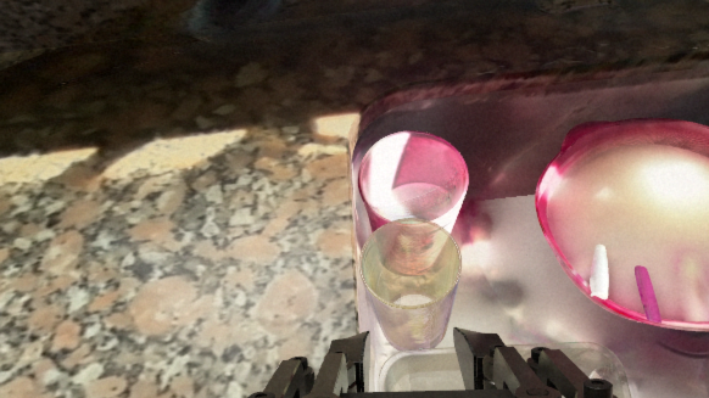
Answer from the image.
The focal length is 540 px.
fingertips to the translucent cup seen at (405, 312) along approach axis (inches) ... 4.3
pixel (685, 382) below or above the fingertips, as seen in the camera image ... below
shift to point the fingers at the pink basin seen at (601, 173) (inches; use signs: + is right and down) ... (6.7, -2.9)
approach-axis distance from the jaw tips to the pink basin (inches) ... 9.0
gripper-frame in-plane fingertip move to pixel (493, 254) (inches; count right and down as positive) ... (3.3, 0.0)
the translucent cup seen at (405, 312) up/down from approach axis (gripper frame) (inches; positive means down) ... 0.6
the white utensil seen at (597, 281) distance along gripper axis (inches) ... 5.9
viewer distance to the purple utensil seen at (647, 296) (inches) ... 15.1
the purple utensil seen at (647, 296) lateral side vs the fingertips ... right
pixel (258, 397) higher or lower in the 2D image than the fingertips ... lower
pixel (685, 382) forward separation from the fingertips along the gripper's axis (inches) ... 6.6
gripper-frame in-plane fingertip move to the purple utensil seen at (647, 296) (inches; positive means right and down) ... (6.8, 0.5)
